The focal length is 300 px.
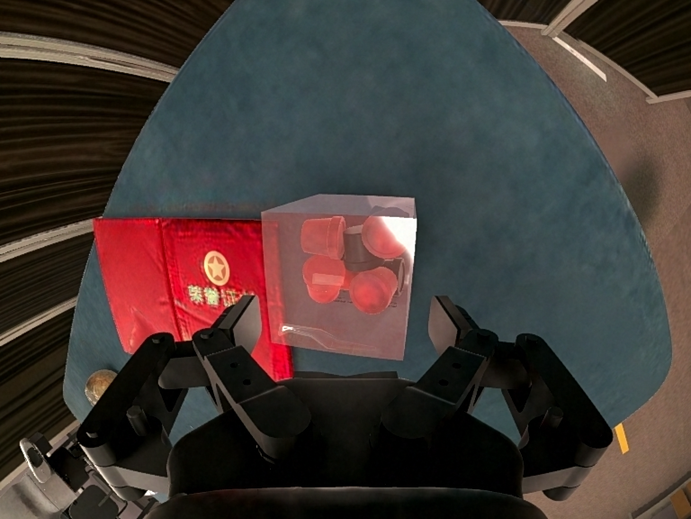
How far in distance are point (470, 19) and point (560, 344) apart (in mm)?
321

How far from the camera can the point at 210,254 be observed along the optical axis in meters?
0.30

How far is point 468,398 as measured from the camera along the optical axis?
8.1 cm

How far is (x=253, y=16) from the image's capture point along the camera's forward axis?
220 millimetres

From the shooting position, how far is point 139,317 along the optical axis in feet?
1.18

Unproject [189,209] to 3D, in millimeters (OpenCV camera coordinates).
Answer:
(-168, -54, 294)

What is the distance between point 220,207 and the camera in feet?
0.94

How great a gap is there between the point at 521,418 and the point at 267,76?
0.30 m

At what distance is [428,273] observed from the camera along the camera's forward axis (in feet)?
0.85

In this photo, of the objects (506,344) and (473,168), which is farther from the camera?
(473,168)

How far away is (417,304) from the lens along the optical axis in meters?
0.27

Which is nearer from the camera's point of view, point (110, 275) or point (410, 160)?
point (410, 160)

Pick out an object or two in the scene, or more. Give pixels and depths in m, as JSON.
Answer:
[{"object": "clear box", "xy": [334, 242], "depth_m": 0.156}]

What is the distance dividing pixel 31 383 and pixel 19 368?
0.250 feet

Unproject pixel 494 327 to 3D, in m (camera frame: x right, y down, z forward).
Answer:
(0.142, 0.065, 0.261)

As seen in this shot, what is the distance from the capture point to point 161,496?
64.9 cm

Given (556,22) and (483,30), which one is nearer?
(483,30)

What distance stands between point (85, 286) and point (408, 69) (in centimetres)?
57.3
